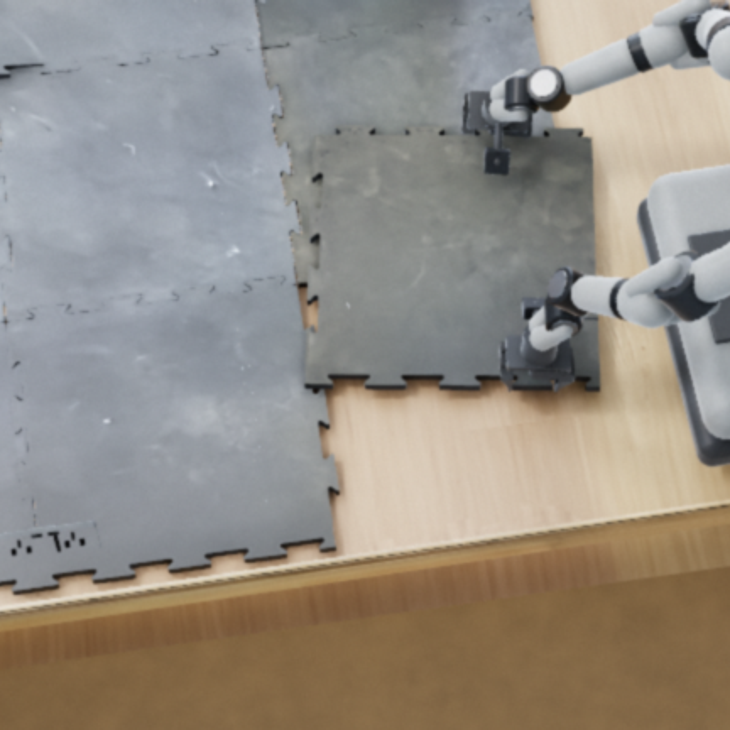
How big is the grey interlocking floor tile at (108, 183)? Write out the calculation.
Physical size ≈ 47.9 cm
Edge pixels: (7, 195), (290, 162)
Size in pixels = √((290 - 7)² + (195 - 162)²) = 285 px
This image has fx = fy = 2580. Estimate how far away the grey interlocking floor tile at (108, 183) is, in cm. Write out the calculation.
Distance = focal length × physical size / size in pixels = 2580 × 47.9 / 285 = 433.6 cm
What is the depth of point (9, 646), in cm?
397.3
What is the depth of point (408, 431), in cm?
416.6
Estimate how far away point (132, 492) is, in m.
4.083
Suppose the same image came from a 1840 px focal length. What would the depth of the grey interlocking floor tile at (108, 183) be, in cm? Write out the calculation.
Distance = focal length × physical size / size in pixels = 1840 × 47.9 / 285 = 309.2 cm
